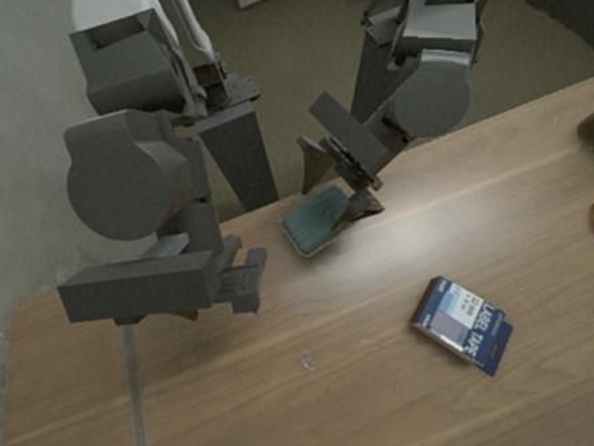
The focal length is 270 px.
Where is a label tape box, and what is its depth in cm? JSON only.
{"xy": [476, 329], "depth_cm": 35.4}
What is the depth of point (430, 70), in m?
0.221
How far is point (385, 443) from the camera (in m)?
0.350
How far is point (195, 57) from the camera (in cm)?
47.2
